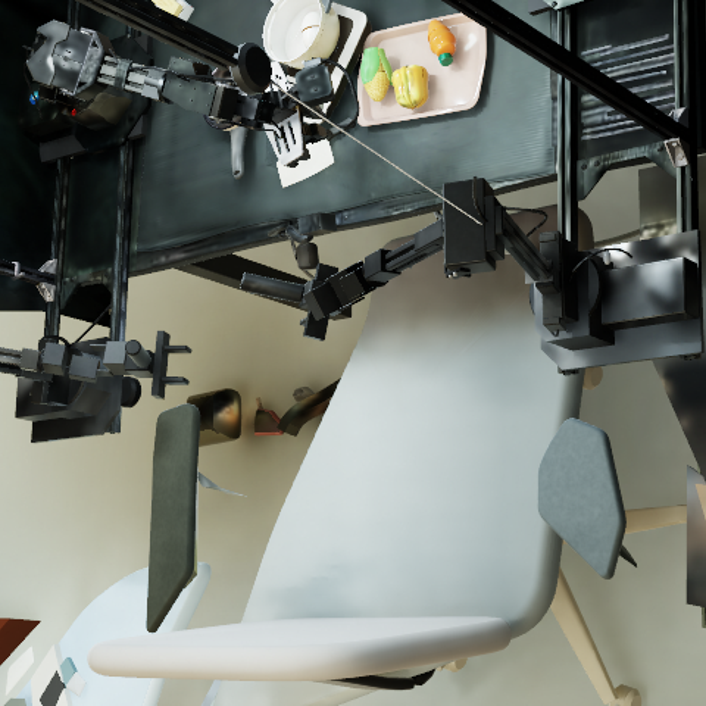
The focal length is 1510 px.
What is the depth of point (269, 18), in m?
2.330
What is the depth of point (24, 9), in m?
2.724
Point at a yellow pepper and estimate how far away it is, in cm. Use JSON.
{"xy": [415, 80], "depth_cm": 216.9}
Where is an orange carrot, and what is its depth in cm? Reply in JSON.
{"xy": [446, 47], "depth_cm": 215.5}
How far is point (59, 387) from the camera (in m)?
2.468
